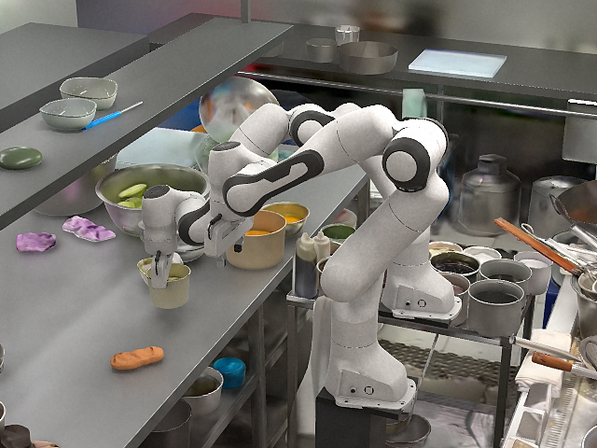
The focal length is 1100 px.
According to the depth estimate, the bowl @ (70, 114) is 10.4 feet from the camera.
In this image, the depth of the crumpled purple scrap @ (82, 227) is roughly 11.9 feet.
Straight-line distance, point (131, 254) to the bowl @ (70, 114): 1.8 feet.
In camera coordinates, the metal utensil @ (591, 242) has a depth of 11.4 feet.
